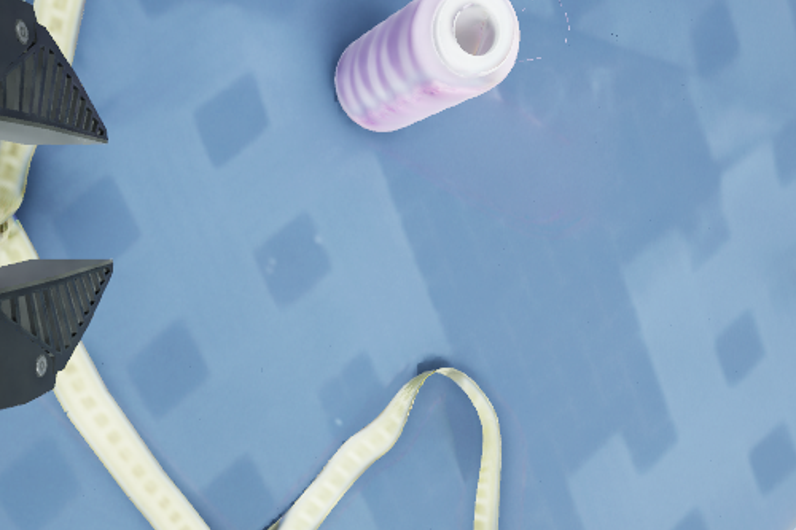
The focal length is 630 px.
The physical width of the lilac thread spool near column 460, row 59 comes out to 4.0 cm.
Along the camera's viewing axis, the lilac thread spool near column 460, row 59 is 21.1 cm out.
